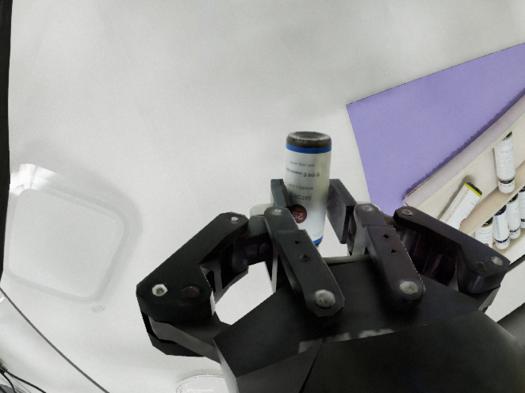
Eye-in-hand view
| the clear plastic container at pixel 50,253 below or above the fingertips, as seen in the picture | below |
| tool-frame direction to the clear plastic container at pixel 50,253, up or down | down |
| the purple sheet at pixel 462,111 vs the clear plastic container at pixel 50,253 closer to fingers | the purple sheet |
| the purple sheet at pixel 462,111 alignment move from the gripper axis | 0.188 m to the right, 0.044 m up |
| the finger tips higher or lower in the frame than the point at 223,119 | lower |
